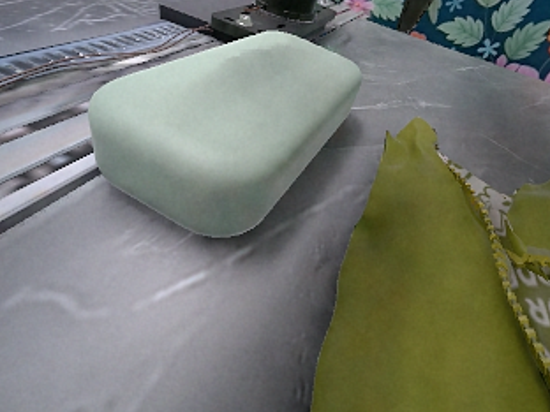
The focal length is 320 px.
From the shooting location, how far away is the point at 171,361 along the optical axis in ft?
0.35

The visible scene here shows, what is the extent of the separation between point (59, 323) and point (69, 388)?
20 mm

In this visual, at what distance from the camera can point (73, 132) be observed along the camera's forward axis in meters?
0.17

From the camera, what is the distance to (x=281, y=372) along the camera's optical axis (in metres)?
0.11

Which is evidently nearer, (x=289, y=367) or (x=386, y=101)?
(x=289, y=367)

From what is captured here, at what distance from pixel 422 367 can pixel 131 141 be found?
121 millimetres

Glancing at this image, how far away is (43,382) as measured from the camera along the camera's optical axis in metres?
0.10

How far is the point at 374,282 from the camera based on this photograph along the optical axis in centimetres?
12.1

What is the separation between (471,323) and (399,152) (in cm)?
10.6

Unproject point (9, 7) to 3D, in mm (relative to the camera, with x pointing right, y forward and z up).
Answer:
(-215, 267, 166)

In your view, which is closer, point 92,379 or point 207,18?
point 92,379

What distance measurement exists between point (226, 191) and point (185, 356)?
0.05m

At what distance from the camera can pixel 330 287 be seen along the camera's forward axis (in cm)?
13.2

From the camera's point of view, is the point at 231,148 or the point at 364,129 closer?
the point at 231,148

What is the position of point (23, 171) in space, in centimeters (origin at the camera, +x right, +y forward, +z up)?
(-10.3, 14.3, 1.6)

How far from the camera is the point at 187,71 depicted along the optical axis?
0.15 meters

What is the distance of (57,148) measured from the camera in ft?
0.51

